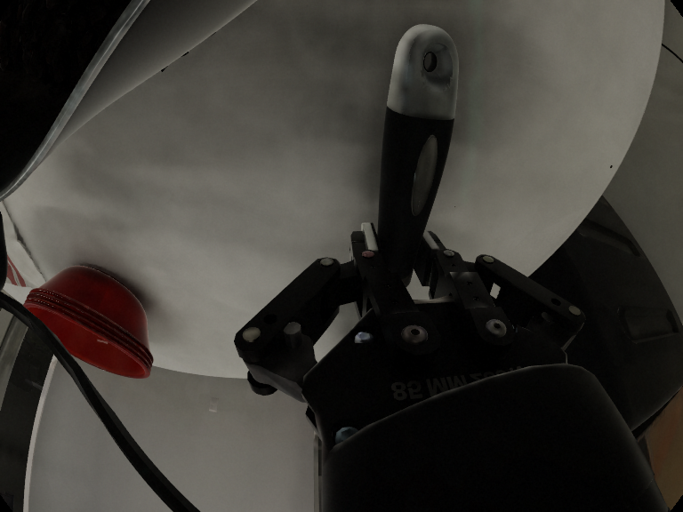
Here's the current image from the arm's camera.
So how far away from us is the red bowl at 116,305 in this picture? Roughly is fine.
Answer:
~20 cm
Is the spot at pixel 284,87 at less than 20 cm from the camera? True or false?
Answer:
true
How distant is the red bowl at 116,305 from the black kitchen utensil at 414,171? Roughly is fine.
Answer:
~27 cm
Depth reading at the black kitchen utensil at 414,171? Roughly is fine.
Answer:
~11 cm
